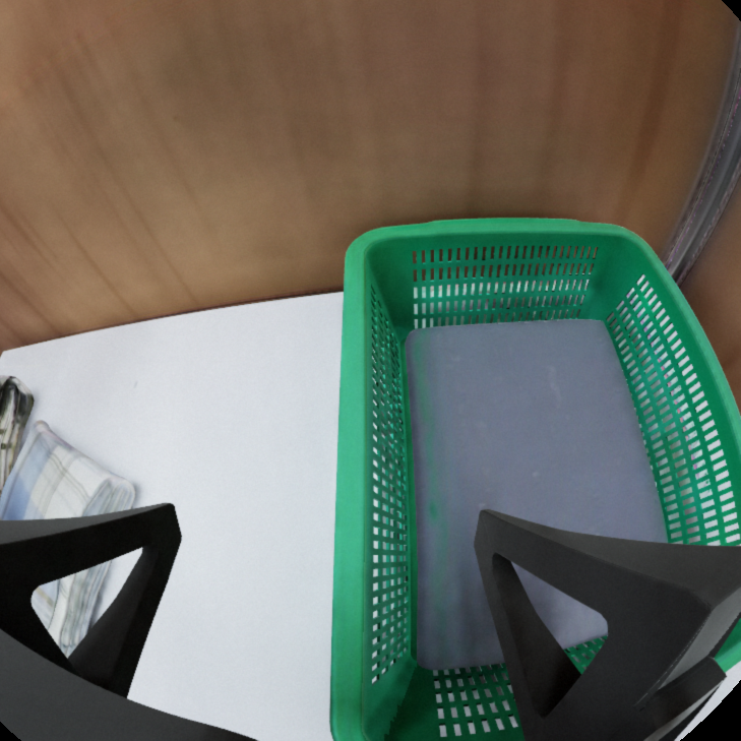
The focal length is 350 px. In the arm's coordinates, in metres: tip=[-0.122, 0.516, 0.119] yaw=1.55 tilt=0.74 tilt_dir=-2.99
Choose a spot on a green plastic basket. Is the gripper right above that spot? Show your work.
Green plastic basket: pixel (390, 265)
Where the gripper would land: (353, 543)
Offset right in the picture ≈ 0.026 m
Offset up in the picture ≈ 0.200 m
Picture right, in the arm's axes = (cos(yaw), sin(yaw)) = (cos(1.55), sin(1.55)) = (0.021, 1.000)
Picture up, in the arm's axes = (-sin(yaw), cos(yaw)) = (-1.000, 0.021)
Move = offset right · picture right + offset up · picture up = 0.026 · (0.021, 1.000) + 0.200 · (-1.000, 0.021) = (-0.199, 0.030) m
Target = tip + move = (-0.122, 0.516) + (-0.199, 0.030) = (-0.321, 0.546) m
Distance to move = √((-0.199)² + 0.030²) = 0.201 m
Lined up (within 0.02 m)? 0.201 ≥ 0.02, so no
